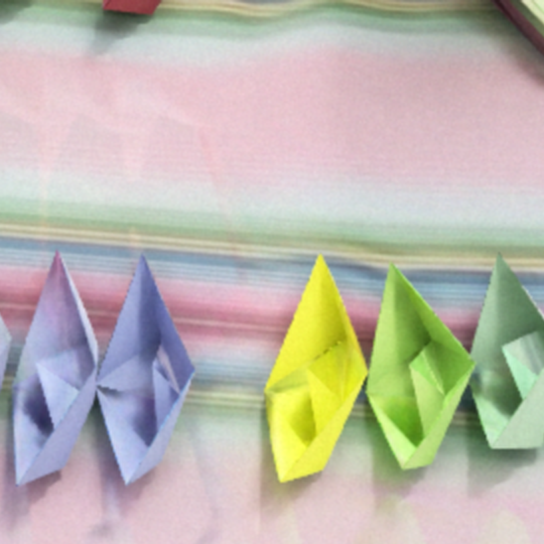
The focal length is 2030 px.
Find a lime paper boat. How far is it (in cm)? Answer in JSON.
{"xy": [402, 368], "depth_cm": 67.7}
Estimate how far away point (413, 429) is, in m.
0.664
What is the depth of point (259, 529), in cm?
64.4
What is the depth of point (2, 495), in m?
0.645
